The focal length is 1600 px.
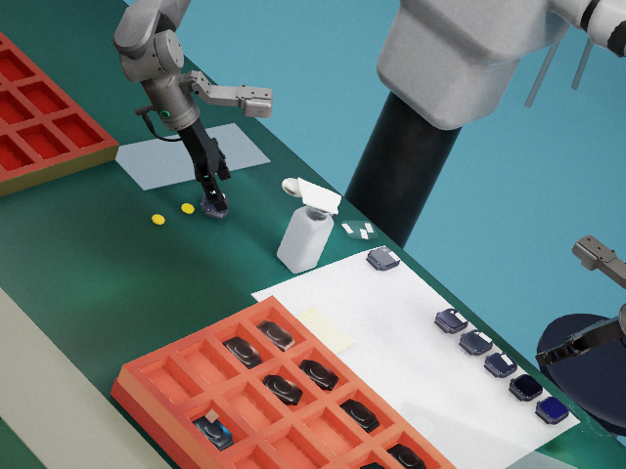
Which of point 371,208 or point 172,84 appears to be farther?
point 371,208

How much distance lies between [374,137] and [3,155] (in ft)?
1.965

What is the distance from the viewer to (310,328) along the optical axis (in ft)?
7.576

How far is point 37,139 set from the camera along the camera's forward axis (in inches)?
95.27

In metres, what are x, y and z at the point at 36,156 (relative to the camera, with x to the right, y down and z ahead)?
(-0.408, -0.115, 2.358)

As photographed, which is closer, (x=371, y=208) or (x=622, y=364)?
(x=371, y=208)

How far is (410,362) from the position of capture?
2332 millimetres

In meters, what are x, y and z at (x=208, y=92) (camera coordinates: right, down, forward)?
(-0.151, -0.206, 2.312)

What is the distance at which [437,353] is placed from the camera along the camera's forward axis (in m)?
2.369

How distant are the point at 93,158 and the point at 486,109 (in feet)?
2.015

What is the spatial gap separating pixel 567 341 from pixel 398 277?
13.41 inches

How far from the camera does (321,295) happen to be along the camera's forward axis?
2.381 metres

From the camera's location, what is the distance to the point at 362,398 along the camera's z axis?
2.159m

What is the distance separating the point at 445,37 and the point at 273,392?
62.5 centimetres

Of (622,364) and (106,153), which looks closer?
(106,153)

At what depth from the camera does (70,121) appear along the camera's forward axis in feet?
8.123

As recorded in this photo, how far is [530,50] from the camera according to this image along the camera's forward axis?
2364 mm
